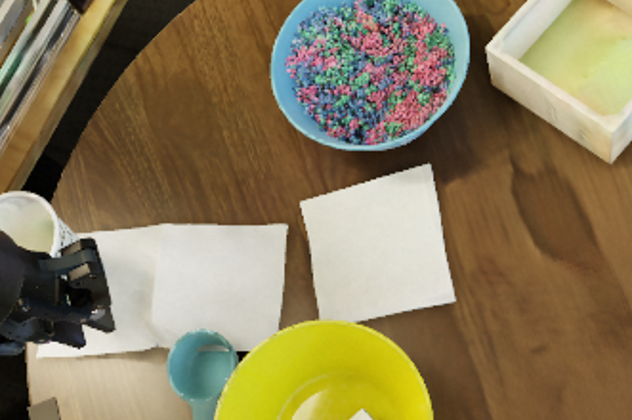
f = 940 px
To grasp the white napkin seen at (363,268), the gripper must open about 11.9 cm.
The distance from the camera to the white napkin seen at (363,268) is 81.9 cm.
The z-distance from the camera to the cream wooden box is 82.7 cm.
